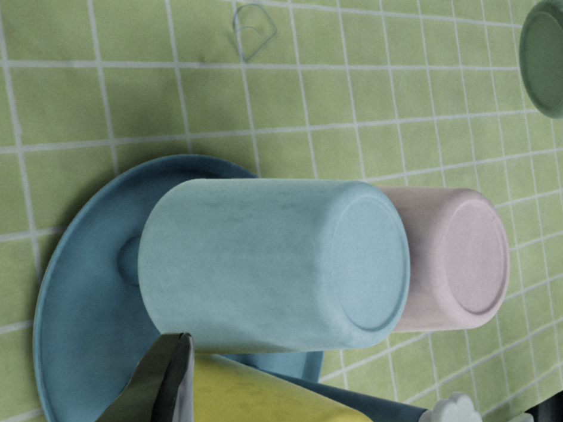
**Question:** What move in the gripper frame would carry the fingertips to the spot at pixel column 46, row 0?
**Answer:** 129 mm left, 63 mm up, 210 mm forward

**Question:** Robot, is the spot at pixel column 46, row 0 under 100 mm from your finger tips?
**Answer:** no

